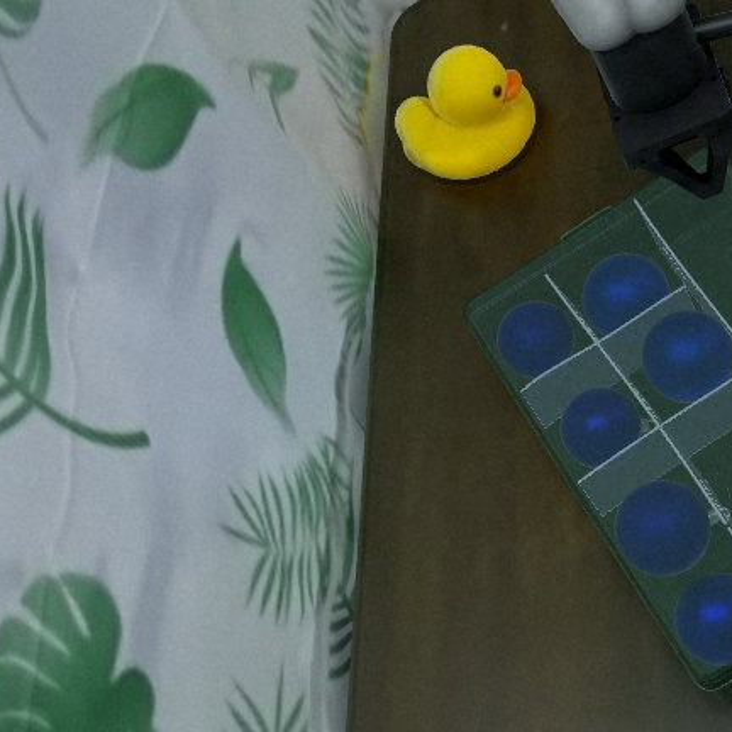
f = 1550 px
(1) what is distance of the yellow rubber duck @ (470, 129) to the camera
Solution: 107.7 cm
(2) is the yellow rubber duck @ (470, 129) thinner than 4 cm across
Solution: no
